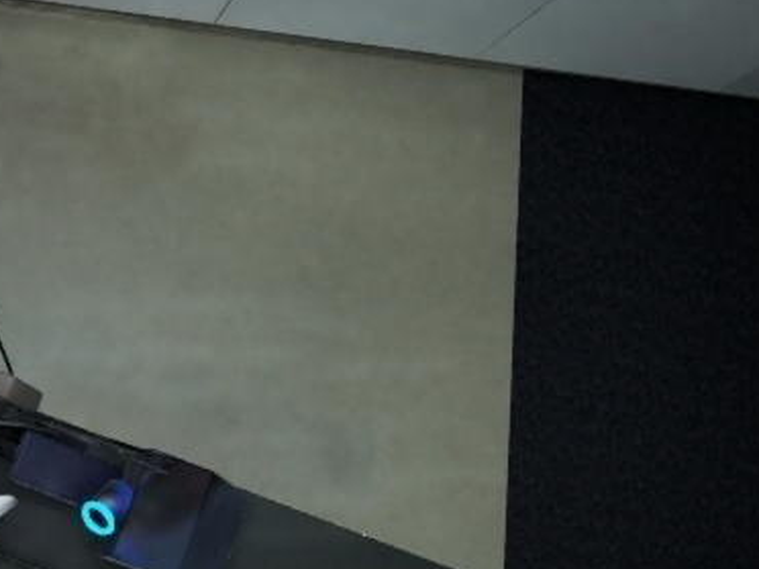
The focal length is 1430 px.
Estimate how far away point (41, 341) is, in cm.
238.8
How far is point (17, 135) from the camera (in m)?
2.409
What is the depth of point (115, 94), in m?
2.452
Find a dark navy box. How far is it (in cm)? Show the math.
Position in the image: (68, 468)
Opposite edges: (56, 497), (75, 449)
Size in the image = sqrt((75 - 56)**2 + (497 - 449)**2) = 52 px
True size ~ 4.9 cm
Distance = focal length * true size / size in the image = 1430 * 4.9 / 52 = 134.8 cm
